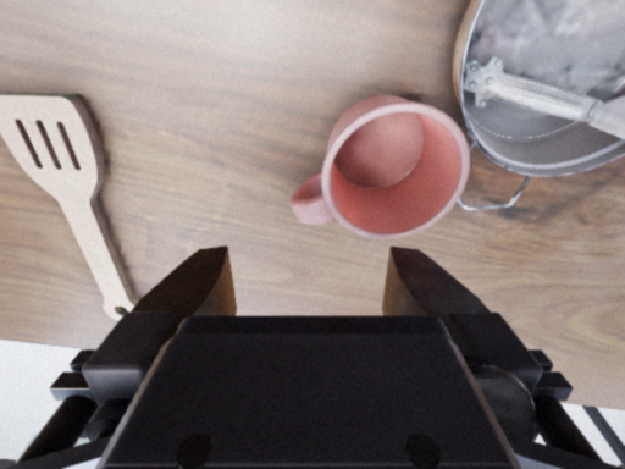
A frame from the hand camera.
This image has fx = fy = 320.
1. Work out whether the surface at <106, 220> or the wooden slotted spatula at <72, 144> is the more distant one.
The surface at <106, 220>, by depth.
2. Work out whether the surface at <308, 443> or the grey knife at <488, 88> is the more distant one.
The grey knife at <488, 88>, by depth.
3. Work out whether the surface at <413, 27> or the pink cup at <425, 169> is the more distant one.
The pink cup at <425, 169>, by depth.
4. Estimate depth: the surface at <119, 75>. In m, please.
I'd say 0.145 m.
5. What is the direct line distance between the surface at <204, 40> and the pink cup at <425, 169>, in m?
approx 0.117 m
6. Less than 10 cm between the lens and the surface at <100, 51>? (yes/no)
No
